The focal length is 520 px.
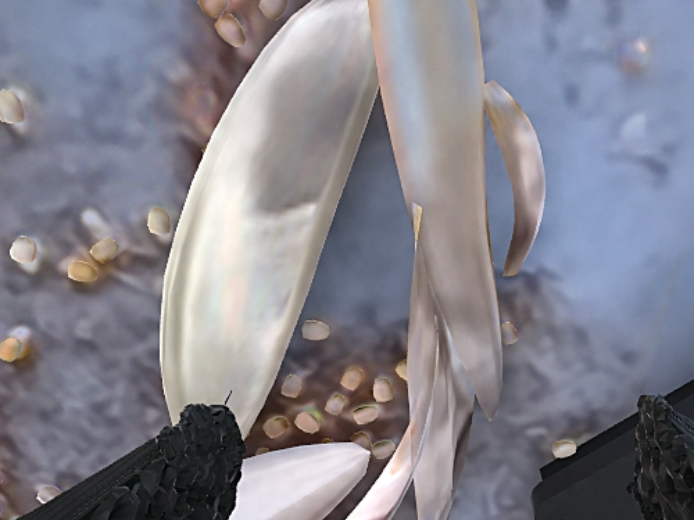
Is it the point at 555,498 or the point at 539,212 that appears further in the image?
the point at 555,498

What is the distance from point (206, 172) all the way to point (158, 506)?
9.8cm

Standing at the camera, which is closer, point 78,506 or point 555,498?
point 78,506

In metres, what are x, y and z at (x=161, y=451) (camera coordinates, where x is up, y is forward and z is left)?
(-0.027, 0.081, 0.024)

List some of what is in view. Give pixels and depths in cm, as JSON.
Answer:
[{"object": "loose husk", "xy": [433, 139], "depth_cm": 13.2}]

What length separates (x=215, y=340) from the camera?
166mm

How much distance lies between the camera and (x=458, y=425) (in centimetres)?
19.7

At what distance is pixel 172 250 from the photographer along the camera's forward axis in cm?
17.0

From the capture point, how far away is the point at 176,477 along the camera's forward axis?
85 mm

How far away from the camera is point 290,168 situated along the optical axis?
0.487 feet

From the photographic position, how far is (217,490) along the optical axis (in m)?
0.10

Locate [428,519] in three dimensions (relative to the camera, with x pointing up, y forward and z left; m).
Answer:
(-0.093, 0.186, -0.031)

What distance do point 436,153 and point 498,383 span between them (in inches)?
4.10

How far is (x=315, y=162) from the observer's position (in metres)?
0.15

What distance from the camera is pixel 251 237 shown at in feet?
0.50

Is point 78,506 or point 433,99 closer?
point 78,506

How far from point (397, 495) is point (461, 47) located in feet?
0.45
